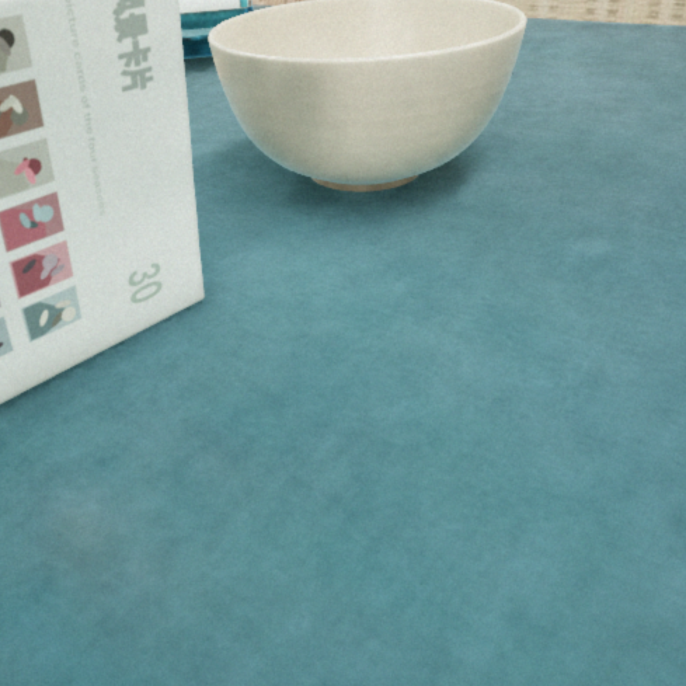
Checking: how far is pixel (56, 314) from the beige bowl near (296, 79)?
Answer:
0.108 m
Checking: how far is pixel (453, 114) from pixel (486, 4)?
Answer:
0.079 m
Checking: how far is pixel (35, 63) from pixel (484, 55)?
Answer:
0.144 m
